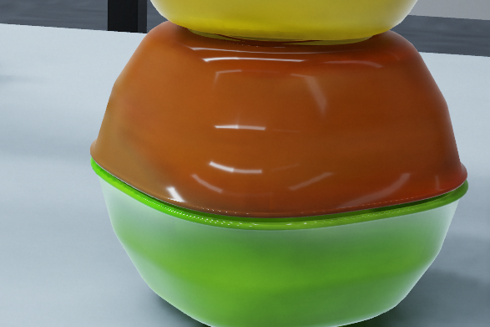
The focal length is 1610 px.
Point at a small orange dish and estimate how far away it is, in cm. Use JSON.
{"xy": [165, 140], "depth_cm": 41.7}
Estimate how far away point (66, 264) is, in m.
0.489
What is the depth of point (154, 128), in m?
0.422
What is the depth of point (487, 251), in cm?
50.9
